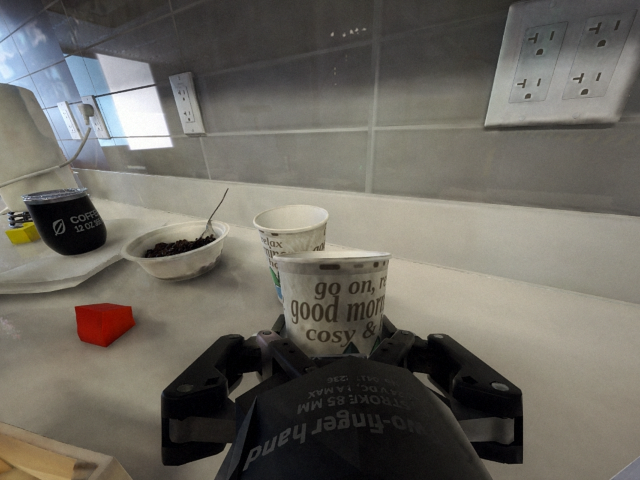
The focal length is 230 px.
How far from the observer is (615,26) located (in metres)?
0.214

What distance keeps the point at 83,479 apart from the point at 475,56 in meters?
0.470

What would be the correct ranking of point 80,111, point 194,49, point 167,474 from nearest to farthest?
point 167,474 → point 194,49 → point 80,111

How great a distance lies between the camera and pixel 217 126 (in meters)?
0.507

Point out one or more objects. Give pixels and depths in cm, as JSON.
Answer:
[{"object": "black tumbler", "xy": [69, 237], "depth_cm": 43.4}, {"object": "white paper towel roll", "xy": [18, 124], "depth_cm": 57.6}, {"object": "red block", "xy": [92, 331], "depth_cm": 26.0}, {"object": "white bowl", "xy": [206, 260], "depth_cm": 37.4}, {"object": "yellow block", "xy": [32, 236], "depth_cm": 54.8}]

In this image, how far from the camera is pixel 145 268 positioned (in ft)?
1.160

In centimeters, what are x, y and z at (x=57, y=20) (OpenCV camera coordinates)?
(-68.6, -57.4, 63.2)

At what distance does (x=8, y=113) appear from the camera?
56.0 centimetres

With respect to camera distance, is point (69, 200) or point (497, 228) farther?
point (69, 200)

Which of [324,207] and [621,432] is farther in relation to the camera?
[324,207]

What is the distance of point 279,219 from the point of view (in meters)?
0.317

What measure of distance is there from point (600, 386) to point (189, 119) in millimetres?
735

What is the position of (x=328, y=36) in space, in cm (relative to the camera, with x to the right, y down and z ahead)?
(1.3, -29.4, 33.9)

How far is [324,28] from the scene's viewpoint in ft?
1.109

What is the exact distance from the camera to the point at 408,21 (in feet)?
0.952

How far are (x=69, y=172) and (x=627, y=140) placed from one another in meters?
1.136

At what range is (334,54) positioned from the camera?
0.344 meters

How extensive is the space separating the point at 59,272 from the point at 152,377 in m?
0.315
